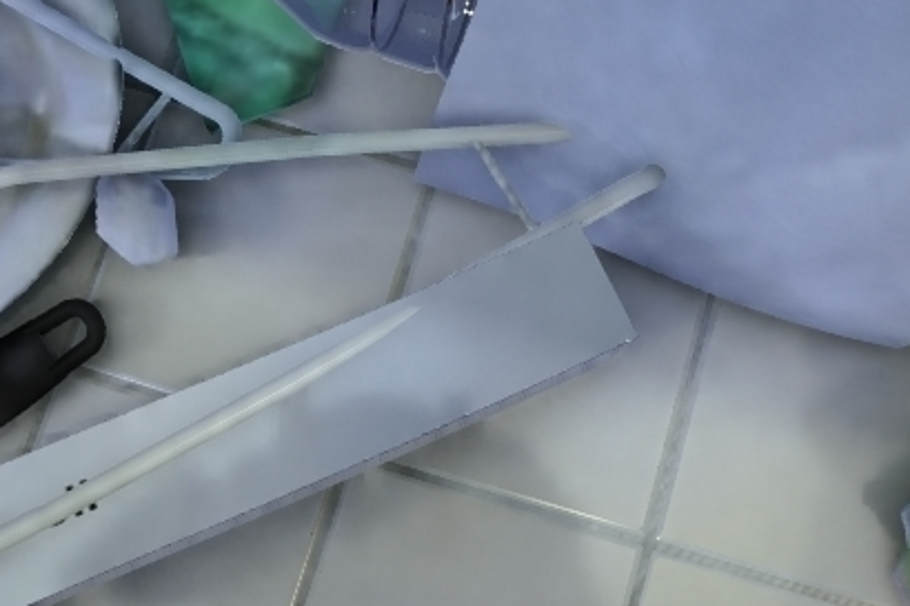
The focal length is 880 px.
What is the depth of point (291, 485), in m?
0.255
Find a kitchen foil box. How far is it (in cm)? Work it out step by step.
Location: (489, 316)
Edge pixels: (127, 413), (186, 547)
Size in the image = √((186 − 127)² + (547 − 413)²) = 146 px
Actual size ≈ 4.6 cm
Depth = focal length × actual size / size in the image = 880 × 4.6 / 146 = 27.7 cm
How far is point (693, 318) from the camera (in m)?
0.324
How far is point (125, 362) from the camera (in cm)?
32.3
